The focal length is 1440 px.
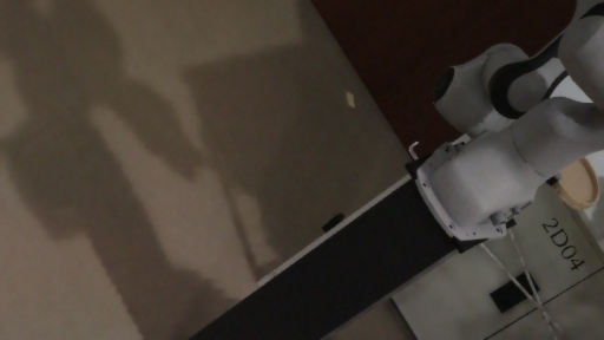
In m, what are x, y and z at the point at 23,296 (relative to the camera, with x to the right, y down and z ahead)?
(-0.518, 0.236, 2.679)

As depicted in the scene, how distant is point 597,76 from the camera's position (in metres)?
2.215

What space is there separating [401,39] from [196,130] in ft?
2.539

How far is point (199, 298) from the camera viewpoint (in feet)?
9.892

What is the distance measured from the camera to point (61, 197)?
9.482ft

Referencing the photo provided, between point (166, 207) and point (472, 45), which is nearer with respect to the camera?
point (166, 207)

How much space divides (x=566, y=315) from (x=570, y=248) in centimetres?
15.5

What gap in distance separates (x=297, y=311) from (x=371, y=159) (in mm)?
1191

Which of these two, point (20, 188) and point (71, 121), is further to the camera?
point (71, 121)

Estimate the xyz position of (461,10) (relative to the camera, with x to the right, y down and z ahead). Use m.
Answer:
(0.413, -0.413, 3.723)

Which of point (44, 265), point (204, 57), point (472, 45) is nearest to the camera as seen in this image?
point (44, 265)

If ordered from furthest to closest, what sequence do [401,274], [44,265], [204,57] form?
[204,57] > [44,265] > [401,274]

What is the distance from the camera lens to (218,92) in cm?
344.9

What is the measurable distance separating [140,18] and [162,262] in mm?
685

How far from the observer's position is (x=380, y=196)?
2.952 meters

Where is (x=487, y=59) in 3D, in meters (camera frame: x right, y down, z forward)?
(0.326, -0.194, 2.534)

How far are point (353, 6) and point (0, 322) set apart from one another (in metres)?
1.625

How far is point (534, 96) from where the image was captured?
2.443 metres

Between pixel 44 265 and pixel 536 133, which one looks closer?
pixel 536 133

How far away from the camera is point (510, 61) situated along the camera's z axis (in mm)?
2469

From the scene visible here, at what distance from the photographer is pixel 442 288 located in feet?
11.057

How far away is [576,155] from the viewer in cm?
231.0

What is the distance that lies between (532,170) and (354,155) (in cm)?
139.9
